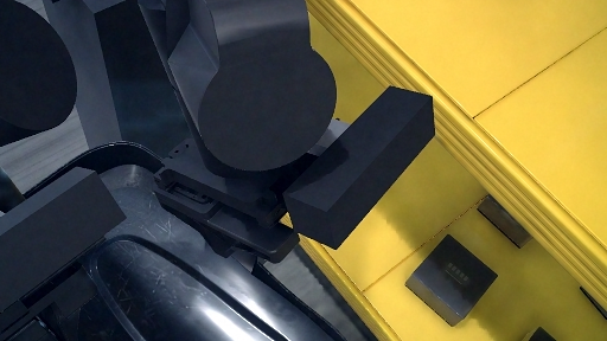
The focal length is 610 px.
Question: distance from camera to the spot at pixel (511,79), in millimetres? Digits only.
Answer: 646

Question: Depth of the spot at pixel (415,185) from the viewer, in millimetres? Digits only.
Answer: 1203

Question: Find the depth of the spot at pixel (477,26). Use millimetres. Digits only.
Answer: 680

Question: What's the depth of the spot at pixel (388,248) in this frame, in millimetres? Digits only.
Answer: 1124

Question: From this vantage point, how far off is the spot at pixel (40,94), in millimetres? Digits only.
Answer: 256

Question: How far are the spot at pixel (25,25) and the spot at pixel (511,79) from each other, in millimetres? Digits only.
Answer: 516

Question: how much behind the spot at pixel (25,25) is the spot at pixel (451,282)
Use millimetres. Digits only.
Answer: 788

